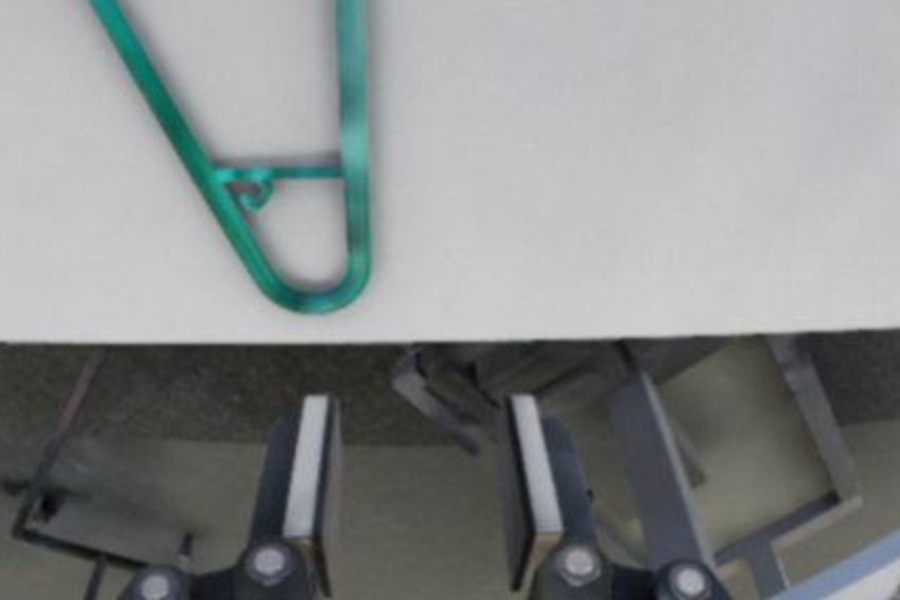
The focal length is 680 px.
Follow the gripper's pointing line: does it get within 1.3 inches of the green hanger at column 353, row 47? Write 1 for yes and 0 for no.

0

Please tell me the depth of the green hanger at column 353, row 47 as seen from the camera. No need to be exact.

8 inches

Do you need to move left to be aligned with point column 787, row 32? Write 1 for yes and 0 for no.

0

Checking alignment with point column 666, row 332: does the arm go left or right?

right

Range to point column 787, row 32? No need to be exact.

8 inches

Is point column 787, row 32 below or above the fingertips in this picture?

above

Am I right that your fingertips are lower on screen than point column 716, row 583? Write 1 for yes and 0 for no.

0

